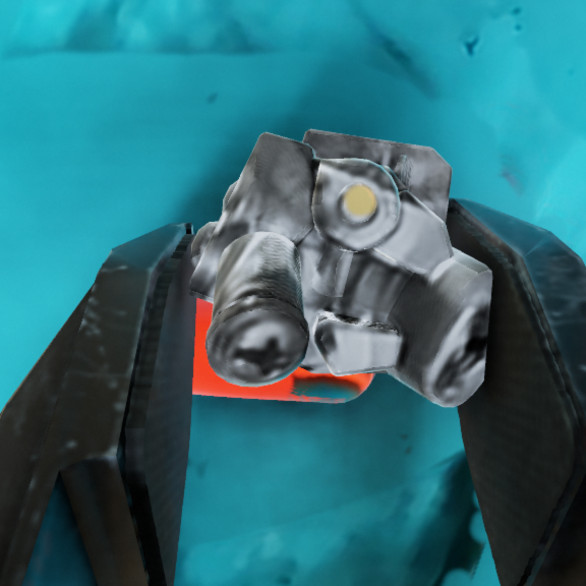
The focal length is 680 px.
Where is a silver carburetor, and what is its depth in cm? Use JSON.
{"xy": [333, 277], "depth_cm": 8.1}
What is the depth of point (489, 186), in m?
0.143
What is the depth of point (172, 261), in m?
0.082
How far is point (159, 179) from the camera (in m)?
0.143
